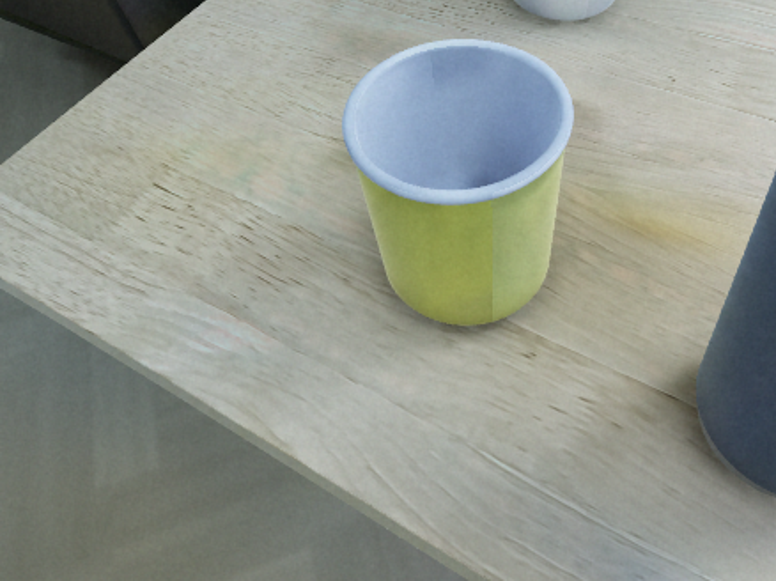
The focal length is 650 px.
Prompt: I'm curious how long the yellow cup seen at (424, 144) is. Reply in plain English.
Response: The physical length of the yellow cup seen at (424, 144) comes to roughly 10.5 centimetres.

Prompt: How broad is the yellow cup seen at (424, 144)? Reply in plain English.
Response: Edge to edge, the yellow cup seen at (424, 144) spans 6.9 centimetres.

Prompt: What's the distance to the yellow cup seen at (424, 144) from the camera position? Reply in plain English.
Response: The estimated depth of the yellow cup seen at (424, 144) from the camera is 26.7 centimetres.

